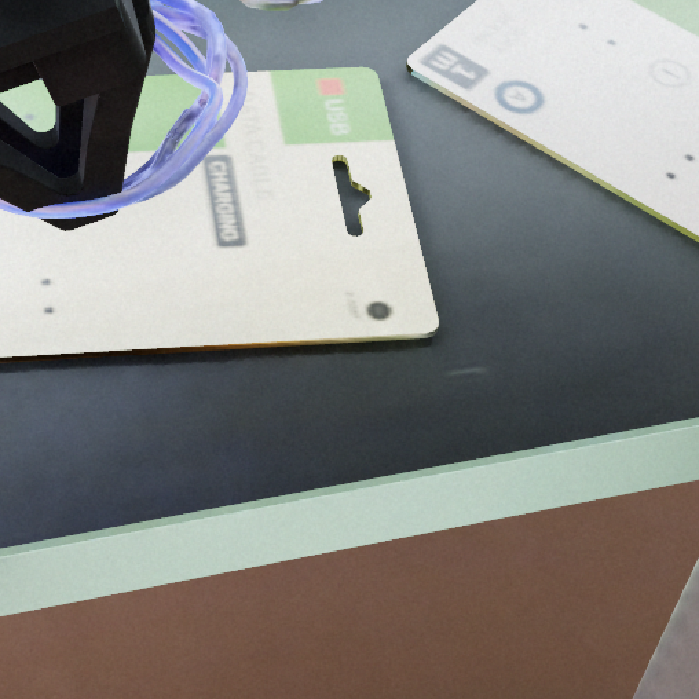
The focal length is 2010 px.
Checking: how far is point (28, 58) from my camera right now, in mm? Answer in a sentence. It's about 369 mm away.
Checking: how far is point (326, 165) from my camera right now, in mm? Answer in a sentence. It's about 555 mm away.
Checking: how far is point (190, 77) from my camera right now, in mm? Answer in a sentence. It's about 499 mm away.
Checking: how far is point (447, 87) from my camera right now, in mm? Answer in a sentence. It's about 583 mm away.
